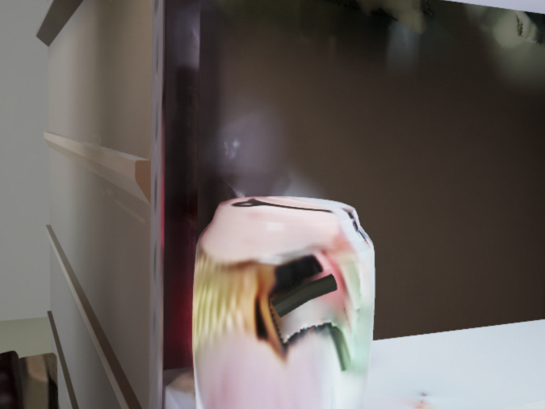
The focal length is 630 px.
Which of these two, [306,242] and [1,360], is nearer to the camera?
[306,242]

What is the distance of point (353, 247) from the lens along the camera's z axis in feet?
1.198

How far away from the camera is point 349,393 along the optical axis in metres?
0.372

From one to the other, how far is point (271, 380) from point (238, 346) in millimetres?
26

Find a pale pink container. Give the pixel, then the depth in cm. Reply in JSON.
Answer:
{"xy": [320, 299], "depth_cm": 35.1}

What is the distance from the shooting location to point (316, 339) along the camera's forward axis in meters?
0.353

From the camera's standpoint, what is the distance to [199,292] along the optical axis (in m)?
0.379

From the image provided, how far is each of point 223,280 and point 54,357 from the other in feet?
2.971

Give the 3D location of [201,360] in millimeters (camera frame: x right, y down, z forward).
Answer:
(-43, 94, 380)

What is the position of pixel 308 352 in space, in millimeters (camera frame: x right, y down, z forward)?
(20, 82, 352)

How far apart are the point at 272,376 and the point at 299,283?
0.055 metres

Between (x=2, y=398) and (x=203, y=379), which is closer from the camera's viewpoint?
(x=203, y=379)

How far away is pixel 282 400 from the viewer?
1.166ft

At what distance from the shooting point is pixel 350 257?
0.361 m

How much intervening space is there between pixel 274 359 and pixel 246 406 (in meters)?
0.034

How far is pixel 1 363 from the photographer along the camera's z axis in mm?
1048

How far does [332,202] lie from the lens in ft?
1.335
